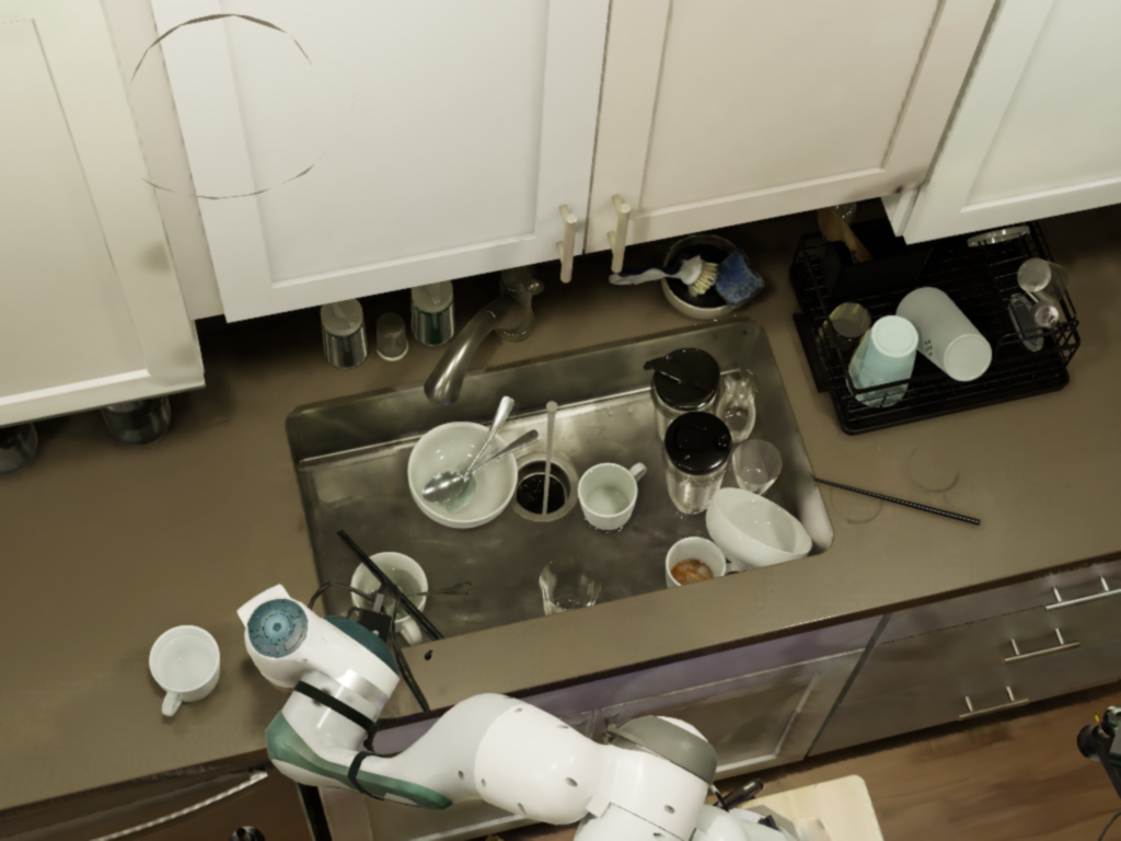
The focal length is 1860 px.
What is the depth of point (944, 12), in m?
1.888
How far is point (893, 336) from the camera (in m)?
2.596
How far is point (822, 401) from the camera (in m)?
2.717
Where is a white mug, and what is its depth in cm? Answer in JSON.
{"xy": [176, 653], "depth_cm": 245.4}
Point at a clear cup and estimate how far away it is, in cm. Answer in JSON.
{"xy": [1043, 281], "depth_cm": 255.0}
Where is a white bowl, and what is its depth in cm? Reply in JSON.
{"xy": [449, 500], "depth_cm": 277.1}
